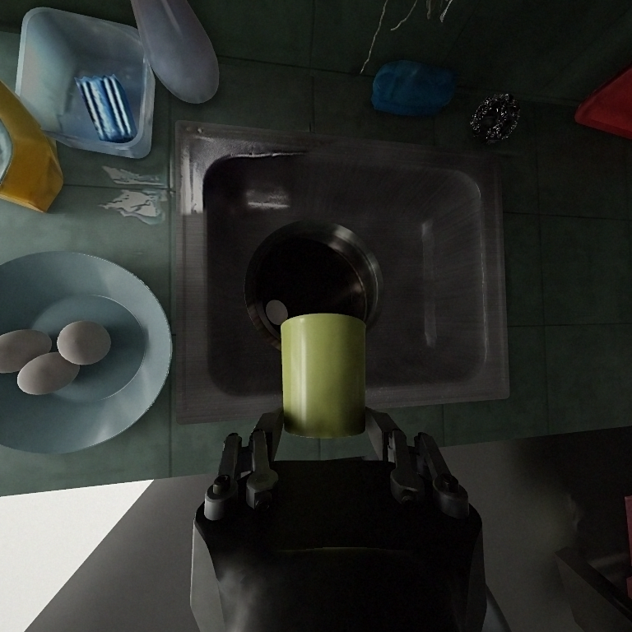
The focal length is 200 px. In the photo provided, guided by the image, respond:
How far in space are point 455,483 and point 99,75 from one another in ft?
1.791

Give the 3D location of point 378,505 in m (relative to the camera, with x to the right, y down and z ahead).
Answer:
(0.021, 0.064, 0.067)

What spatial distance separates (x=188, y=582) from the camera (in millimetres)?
1057

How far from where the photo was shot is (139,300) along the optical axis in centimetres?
25.3

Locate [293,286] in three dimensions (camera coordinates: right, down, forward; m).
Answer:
(-0.050, -0.064, 0.435)

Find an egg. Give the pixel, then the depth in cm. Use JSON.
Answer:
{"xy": [30, 378], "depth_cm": 21.4}

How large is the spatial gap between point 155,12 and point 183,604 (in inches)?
82.78

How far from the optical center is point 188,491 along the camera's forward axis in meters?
1.068

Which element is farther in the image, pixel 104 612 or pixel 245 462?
pixel 104 612

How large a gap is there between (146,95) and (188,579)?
1929 mm

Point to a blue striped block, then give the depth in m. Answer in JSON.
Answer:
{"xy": [107, 95], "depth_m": 0.254}

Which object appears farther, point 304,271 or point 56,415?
point 304,271

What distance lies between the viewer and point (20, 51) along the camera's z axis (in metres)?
0.230

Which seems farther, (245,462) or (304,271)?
(304,271)

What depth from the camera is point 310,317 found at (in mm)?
156

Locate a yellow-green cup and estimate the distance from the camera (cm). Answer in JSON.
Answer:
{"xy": [321, 401], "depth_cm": 13.8}

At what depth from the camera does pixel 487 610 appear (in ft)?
0.806

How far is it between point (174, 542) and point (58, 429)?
4.654 ft

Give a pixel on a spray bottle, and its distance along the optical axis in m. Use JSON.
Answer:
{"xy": [172, 44], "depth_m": 0.227}

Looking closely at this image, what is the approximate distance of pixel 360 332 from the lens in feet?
0.542

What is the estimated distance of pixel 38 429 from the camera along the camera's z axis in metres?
0.233
